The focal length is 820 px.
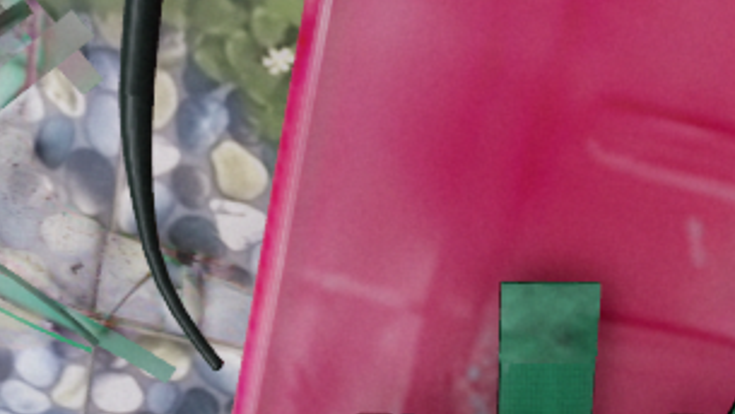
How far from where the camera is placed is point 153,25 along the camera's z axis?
19.1 centimetres

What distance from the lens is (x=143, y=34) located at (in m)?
0.191

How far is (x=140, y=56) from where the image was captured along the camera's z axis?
0.633 ft

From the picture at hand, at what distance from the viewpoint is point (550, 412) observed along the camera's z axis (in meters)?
0.134

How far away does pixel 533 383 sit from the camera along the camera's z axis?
0.132 meters

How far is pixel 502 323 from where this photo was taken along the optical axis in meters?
0.129

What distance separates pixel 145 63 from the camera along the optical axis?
19.4cm

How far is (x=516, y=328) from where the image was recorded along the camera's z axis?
0.129 metres
